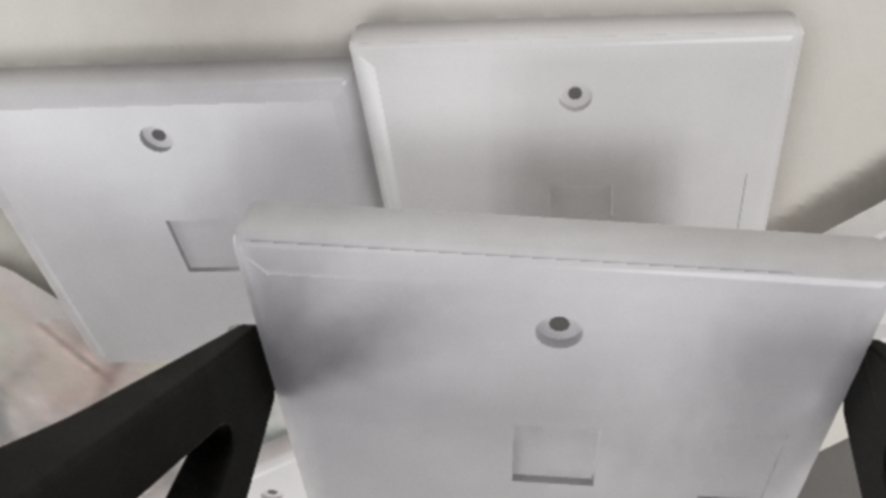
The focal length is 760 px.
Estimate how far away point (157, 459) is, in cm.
8.7
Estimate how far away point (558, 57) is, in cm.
14.8
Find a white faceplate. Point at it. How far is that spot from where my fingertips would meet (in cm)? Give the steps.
Where the fingertips would meet: pixel (556, 363), depth: about 11.6 cm
White faceplate: pixel (640, 468), depth: about 12.7 cm
Ahead = object depth - fingertip depth = 12.7 - 11.6 = 1.1 cm
Right of the fingertips: about 1.4 cm
Down from the fingertips: about 2.0 cm
Total distance = sqrt(ahead^2 + right^2 + down^2) = sqrt(1.1^2 + 1.4^2 + 2.0^2) = 2.7 cm
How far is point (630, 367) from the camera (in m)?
0.110
